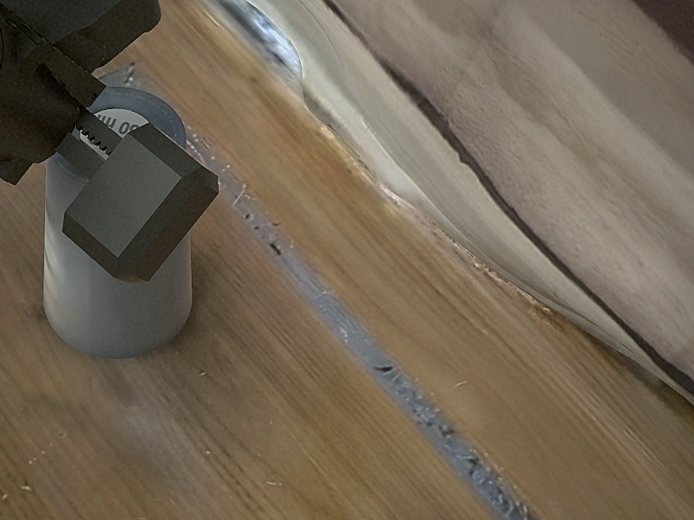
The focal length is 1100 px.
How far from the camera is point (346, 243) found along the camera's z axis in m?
0.756

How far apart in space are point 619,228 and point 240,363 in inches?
9.82

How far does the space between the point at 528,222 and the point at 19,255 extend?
329mm

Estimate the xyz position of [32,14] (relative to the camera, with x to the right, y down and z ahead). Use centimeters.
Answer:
(-13.1, -10.3, 46.4)

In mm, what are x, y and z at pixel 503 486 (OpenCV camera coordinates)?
(95, 137, 666)

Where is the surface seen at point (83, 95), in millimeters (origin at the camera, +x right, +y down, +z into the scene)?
(-114, -71, 480)

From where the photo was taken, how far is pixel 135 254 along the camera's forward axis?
47.0cm

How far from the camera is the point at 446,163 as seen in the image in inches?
29.98

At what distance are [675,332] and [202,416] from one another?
288mm

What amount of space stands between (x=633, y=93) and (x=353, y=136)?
0.237 meters

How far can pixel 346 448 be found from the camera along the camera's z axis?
664 mm

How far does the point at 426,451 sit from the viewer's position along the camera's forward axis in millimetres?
671

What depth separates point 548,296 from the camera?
2.419 ft

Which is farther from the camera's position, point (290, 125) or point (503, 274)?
point (290, 125)

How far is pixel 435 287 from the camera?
74.6 centimetres

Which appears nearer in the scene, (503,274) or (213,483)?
(213,483)

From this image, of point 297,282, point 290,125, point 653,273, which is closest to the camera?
point 653,273

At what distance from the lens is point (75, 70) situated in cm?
46.5

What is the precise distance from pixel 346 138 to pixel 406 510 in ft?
0.951

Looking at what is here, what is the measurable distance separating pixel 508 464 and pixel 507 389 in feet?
0.174

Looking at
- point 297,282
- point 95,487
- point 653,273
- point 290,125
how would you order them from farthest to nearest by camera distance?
point 290,125, point 297,282, point 653,273, point 95,487

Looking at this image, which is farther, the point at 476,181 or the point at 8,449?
the point at 476,181

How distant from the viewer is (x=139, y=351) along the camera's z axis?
0.674m
